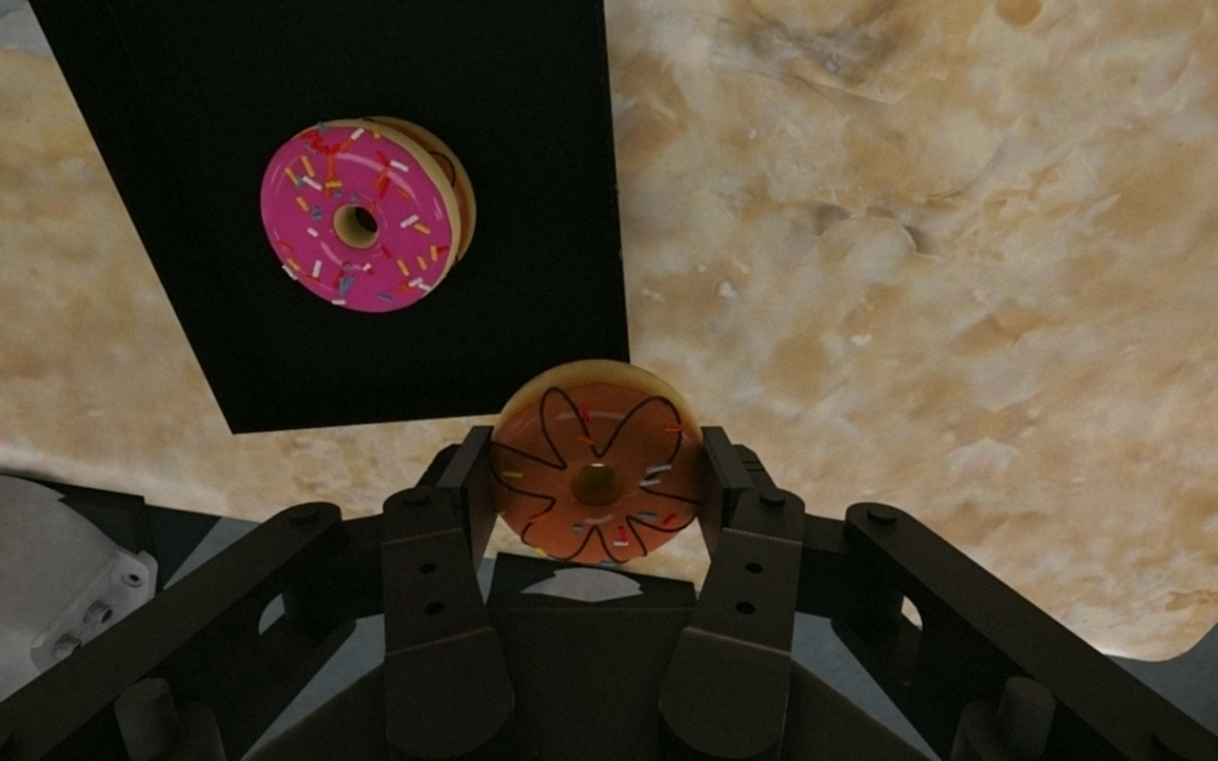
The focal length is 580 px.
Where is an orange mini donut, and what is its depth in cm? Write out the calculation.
Position in the image: (525, 488)
Opposite edges: (489, 462), (703, 462)
Apparent size = 703 - 489 = 214 px
True size ~ 5.0 cm
Distance from the camera = focal length * true size / apparent size = 580 * 5.0 / 214 = 13.6 cm
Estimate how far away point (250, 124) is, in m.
0.193
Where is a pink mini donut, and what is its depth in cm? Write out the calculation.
Position in the image: (375, 171)
Opposite edges: (310, 289), (410, 138)
Apparent size = sqrt((410 - 310)**2 + (289 - 138)**2) = 181 px
True size ~ 5.4 cm
Distance from the camera = focal length * true size / apparent size = 580 * 5.4 / 181 = 17.3 cm
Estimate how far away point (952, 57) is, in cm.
31.7
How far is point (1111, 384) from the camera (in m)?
0.416
